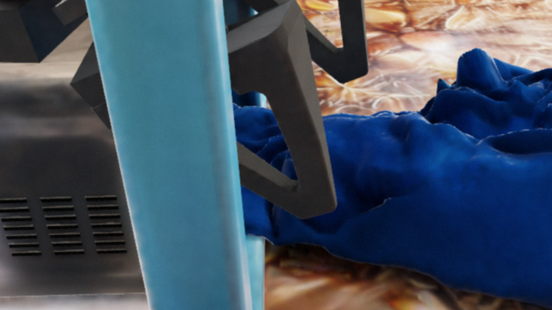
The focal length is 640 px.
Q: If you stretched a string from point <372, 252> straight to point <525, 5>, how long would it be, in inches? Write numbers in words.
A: fourteen inches
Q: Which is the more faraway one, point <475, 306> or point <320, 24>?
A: point <320, 24>
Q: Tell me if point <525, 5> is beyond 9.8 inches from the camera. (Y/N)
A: Y
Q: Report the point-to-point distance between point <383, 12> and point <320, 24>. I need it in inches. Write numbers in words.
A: two inches
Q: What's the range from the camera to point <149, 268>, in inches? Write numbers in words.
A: five inches
